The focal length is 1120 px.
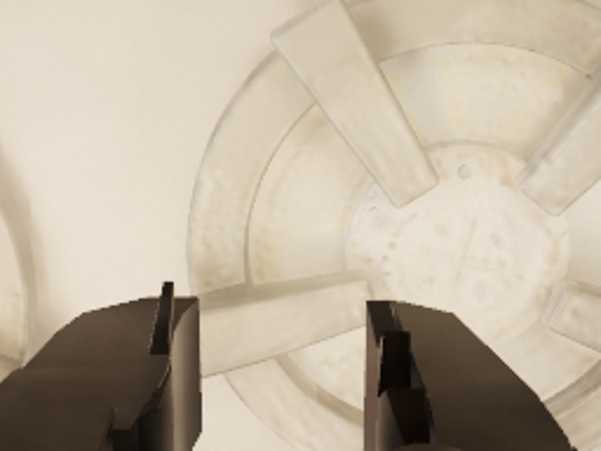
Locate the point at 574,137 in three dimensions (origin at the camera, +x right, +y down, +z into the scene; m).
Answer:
(0.060, -0.019, 0.245)

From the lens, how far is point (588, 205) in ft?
0.90

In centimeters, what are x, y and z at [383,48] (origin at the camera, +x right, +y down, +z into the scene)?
(1.9, -4.0, 25.1)

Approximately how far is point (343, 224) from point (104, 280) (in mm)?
61

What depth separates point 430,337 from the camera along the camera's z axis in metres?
0.13

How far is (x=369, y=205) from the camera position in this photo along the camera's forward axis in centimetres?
26.4

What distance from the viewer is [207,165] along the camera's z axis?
0.26 m

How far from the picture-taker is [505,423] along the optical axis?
0.359 feet

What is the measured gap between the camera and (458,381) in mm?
119

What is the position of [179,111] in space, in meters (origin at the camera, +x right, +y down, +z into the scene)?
(-0.029, -0.027, 0.264)

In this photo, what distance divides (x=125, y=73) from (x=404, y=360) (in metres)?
0.15

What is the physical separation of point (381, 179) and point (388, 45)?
0.03 m

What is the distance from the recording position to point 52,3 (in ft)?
0.83

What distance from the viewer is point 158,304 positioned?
5.37 inches

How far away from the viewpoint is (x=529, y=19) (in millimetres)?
250
